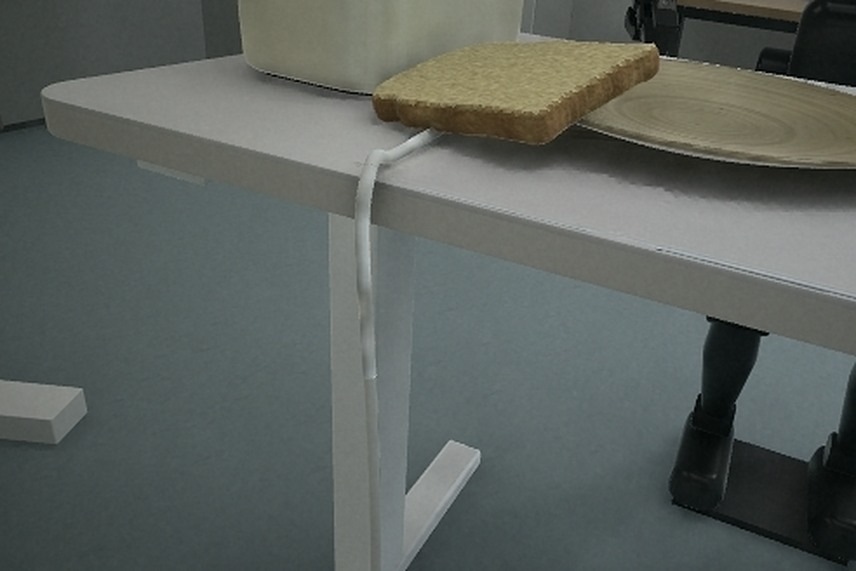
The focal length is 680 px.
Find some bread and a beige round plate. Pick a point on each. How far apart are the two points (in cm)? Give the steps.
Bread: at (569, 73), depth: about 39.1 cm
Beige round plate: at (778, 129), depth: about 49.7 cm
Gap in the image plane: about 16.1 cm
Depth gap = 49.7 - 39.1 = 10.6 cm
Straight-line distance = sqrt(gap in the image plane^2 + depth gap^2) = sqrt(16.1^2 + 10.6^2) = 19.3 cm
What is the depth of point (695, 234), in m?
0.315
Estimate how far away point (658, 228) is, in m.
0.316
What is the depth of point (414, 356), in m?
1.476
